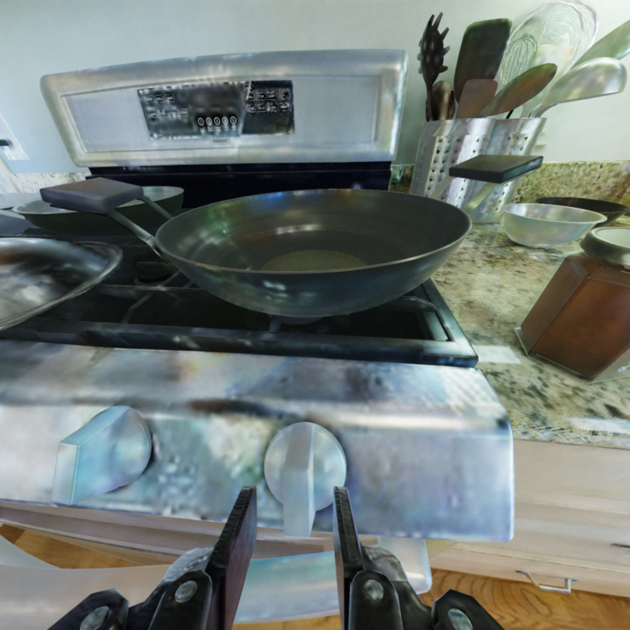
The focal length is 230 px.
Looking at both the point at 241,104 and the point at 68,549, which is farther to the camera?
the point at 68,549

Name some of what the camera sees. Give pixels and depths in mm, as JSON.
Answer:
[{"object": "dark grey pan", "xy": [227, 248], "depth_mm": 272}, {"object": "steel ladle", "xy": [612, 78], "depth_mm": 311}, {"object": "pan lid", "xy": [47, 285], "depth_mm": 225}, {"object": "stove knob", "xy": [317, 455], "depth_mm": 132}]

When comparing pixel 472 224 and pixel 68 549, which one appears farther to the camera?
pixel 68 549

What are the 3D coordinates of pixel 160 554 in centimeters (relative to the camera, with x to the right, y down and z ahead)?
(-23.9, 37.0, 35.5)

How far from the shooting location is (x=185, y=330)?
0.201 meters

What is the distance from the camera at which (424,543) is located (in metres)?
0.161

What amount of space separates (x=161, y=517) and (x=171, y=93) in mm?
694

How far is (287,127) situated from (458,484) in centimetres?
60.6

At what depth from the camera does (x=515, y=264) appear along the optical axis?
0.347 meters

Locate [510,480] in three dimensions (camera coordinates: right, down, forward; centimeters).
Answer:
(11.3, 9.5, 13.2)

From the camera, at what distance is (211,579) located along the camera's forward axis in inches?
2.59

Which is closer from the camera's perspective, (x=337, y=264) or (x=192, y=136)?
(x=337, y=264)

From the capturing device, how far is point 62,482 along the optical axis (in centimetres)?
12.1

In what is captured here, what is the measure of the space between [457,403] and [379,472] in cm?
6.5

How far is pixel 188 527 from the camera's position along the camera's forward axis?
205mm

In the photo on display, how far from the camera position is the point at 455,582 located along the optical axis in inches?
27.40

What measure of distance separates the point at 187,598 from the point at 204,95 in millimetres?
678

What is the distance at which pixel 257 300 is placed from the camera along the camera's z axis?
13.8cm
